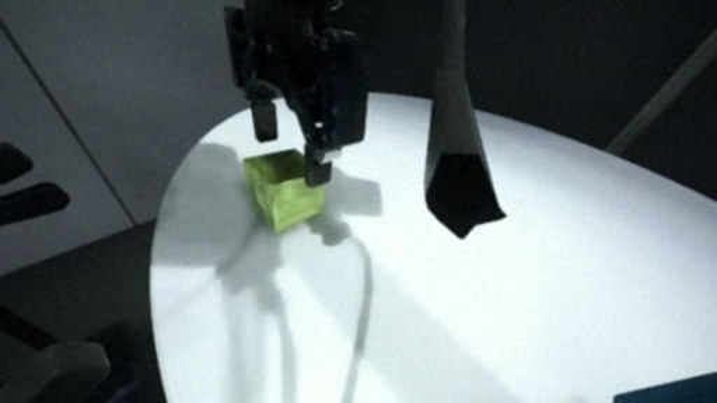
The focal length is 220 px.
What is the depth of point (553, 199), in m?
0.351
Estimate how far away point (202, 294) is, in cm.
15.5
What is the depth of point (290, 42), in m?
0.129
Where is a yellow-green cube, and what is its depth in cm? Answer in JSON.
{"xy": [286, 185], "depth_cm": 18.7}
